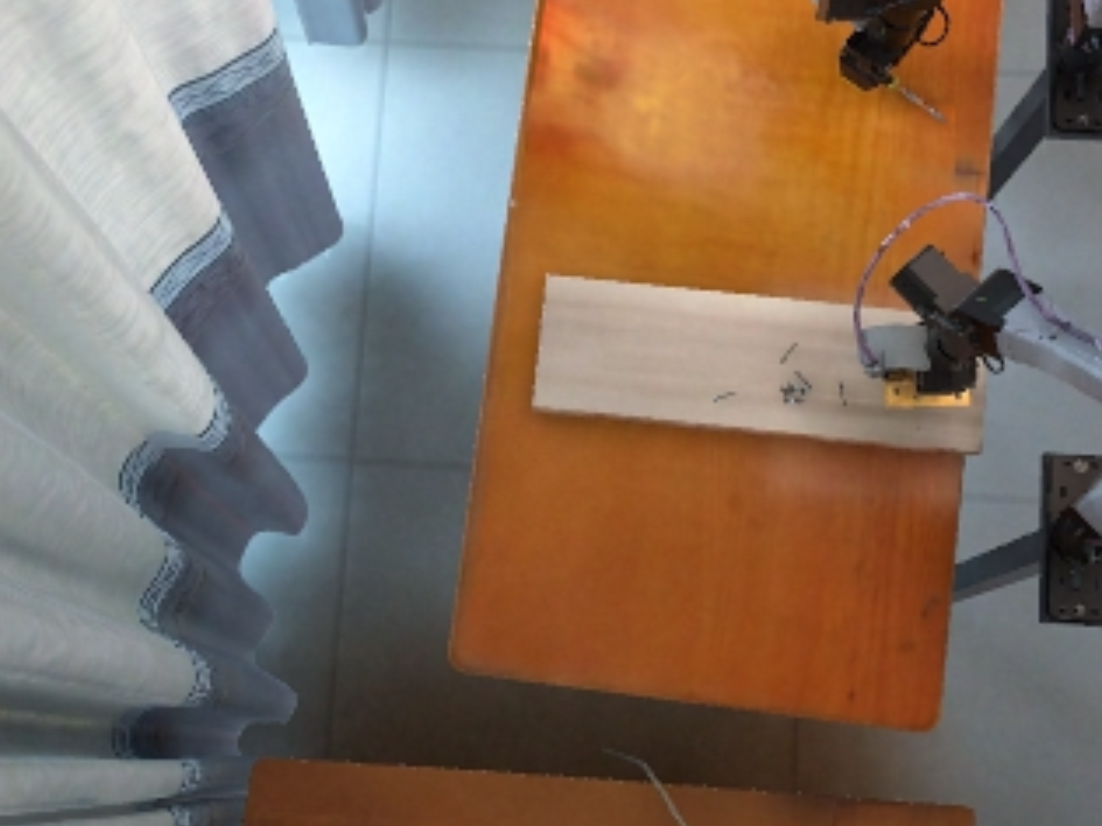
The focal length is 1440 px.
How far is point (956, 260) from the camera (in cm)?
181.9
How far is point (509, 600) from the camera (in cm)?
177.6
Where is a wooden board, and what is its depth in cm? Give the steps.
Position in the image: (641, 351)
Opposite edges: (756, 430), (770, 298)
Size in the image = sqrt((770 - 756)^2 + (430 - 298)^2) = 133 px
True size: about 16.7 cm
Distance = focal length * true size / size in the image = 1440 * 16.7 / 133 = 180.8 cm
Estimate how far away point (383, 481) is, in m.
2.553
